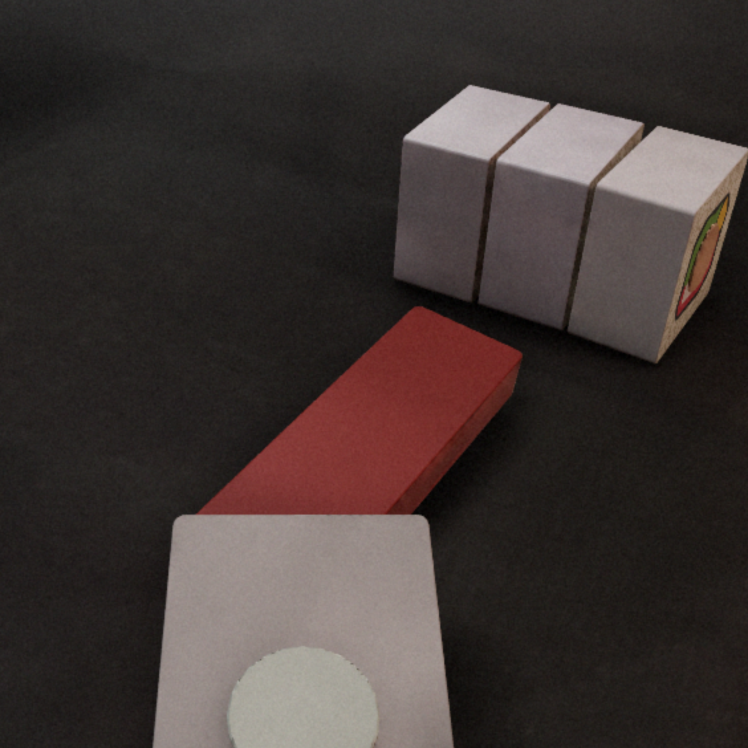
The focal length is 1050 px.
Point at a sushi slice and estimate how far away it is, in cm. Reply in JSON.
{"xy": [620, 283], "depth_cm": 22.2}
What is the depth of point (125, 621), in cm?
17.1
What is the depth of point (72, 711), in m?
0.158
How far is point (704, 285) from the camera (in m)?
0.243
